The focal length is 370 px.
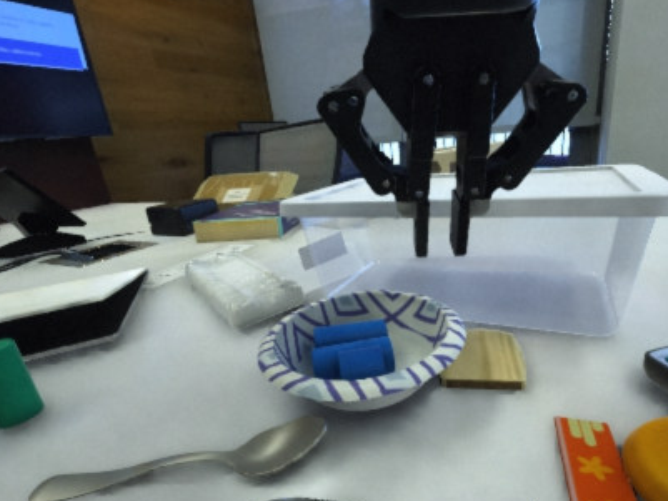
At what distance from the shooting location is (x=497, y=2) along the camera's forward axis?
135mm

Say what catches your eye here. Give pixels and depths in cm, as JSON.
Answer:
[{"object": "white translucent pack", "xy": [230, 292], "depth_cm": 43.0}, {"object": "orange strip", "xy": [593, 491], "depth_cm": 15.5}, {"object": "green cylinder", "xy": [15, 386], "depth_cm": 29.1}]

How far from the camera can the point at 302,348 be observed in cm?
30.2

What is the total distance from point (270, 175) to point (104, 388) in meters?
0.833

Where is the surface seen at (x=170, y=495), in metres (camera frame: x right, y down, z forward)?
(-0.086, 0.134, 0.208)

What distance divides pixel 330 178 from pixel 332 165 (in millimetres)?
50

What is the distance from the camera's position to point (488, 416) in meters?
0.216

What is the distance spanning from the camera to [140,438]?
0.256 meters

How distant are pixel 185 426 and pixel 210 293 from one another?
0.706 feet

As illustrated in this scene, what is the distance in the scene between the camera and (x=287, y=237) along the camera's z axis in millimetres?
770

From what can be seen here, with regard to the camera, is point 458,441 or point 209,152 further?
point 209,152

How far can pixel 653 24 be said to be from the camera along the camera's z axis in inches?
53.79

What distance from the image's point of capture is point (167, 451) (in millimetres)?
240

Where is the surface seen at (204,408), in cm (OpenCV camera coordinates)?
(-9.1, 11.5, 27.5)

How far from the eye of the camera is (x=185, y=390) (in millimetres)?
302

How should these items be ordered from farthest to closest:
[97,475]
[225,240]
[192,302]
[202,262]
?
[225,240] > [202,262] > [192,302] > [97,475]

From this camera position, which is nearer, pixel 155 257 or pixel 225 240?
pixel 155 257

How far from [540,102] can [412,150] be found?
0.216 feet
